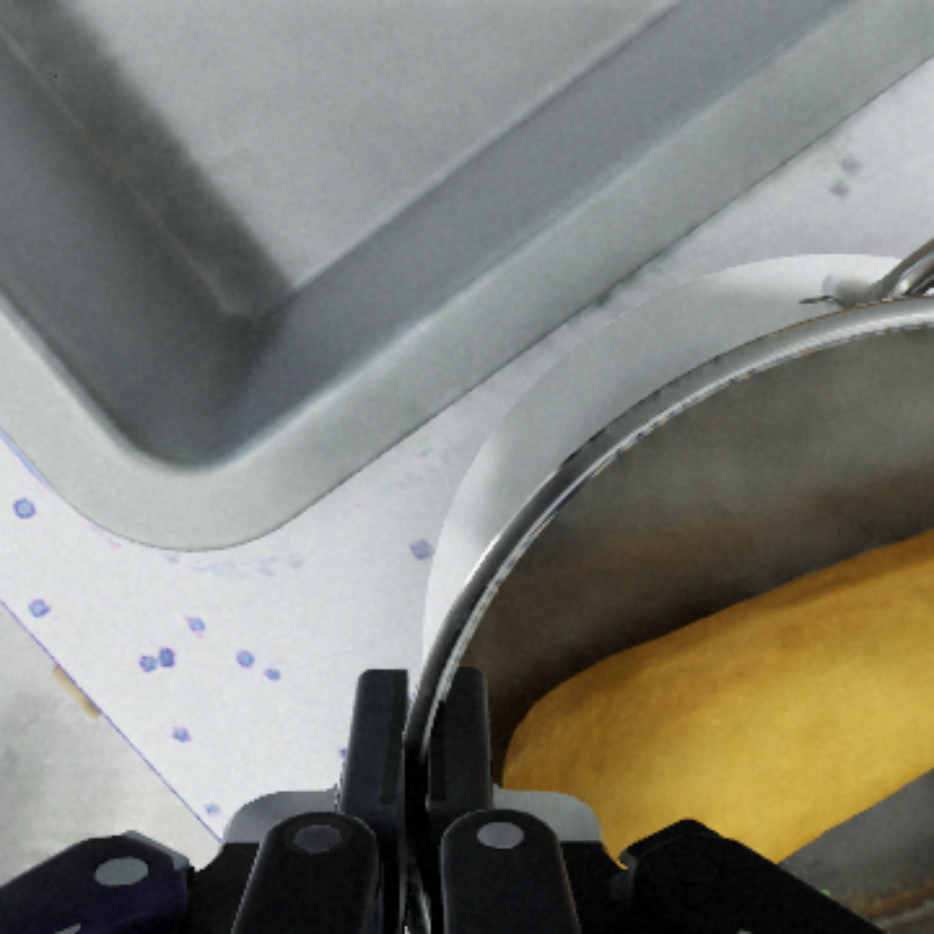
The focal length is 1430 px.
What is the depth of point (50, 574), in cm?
23.8
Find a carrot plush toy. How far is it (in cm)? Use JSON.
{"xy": [896, 652], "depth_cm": 20.1}
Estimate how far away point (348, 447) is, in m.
0.228
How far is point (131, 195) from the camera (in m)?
0.283
